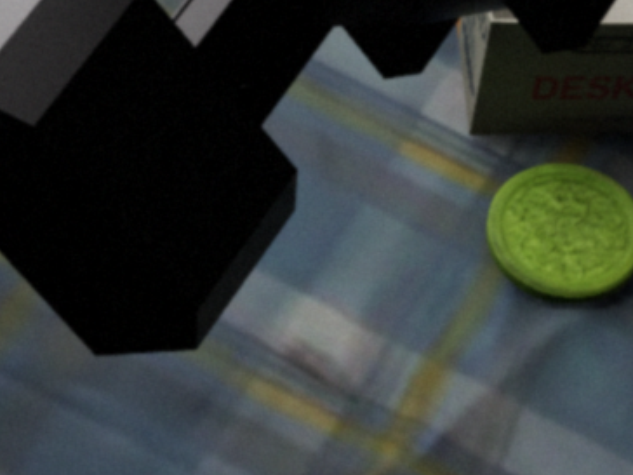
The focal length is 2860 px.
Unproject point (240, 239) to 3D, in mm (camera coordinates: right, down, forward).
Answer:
(-13, 0, 487)

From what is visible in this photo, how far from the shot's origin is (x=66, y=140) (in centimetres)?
46.5

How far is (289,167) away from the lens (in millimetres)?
495

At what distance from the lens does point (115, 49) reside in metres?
0.47

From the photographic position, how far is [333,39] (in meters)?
0.84

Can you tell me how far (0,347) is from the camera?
0.78 metres

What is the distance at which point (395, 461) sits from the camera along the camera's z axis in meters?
0.77

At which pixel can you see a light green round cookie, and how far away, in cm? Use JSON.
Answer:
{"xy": [536, 230], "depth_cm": 80.1}

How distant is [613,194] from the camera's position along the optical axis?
80.9 centimetres

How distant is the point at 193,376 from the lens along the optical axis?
0.78m

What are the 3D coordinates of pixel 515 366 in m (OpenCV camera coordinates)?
(0.054, 0.035, 0.782)
